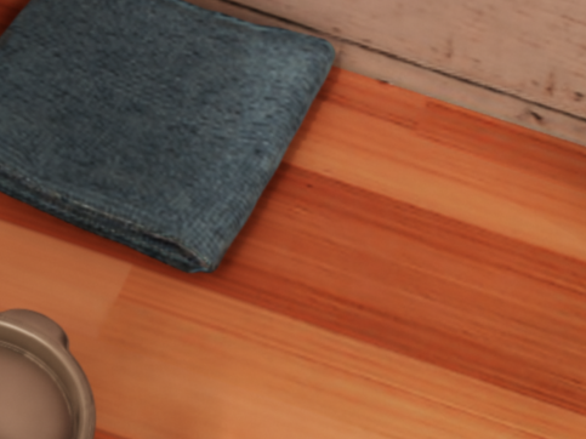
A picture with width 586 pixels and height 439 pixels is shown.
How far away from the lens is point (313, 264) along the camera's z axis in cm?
53.9

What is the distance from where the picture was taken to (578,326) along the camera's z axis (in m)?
0.538

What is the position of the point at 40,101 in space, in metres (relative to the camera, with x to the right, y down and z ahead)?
(-0.081, -0.038, 0.551)

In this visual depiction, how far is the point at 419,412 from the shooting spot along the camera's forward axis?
0.509 metres

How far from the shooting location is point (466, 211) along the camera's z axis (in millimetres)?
562

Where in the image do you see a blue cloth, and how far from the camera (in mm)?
(89, 86), 558 mm

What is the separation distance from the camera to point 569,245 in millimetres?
559

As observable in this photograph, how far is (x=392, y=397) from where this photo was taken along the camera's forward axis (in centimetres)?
51.2

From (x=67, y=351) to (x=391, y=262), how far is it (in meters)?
0.141

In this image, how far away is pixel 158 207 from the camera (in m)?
0.530

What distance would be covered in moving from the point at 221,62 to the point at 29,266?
0.101m

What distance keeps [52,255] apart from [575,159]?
7.21 inches

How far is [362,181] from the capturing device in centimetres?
56.3

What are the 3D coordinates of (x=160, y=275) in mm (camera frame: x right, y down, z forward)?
(-41, 17, 528)
